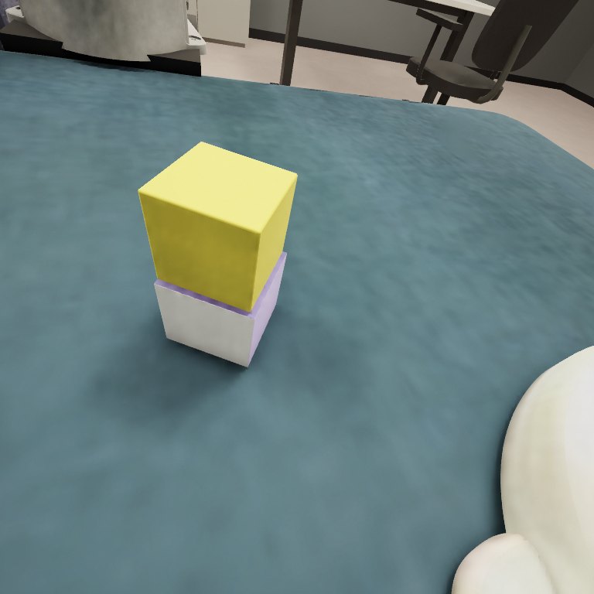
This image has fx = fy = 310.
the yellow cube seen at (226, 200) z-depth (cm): 9
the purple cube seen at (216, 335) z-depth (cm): 12
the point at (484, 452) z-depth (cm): 13
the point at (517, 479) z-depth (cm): 11
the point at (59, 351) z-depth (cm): 12
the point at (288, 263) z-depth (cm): 18
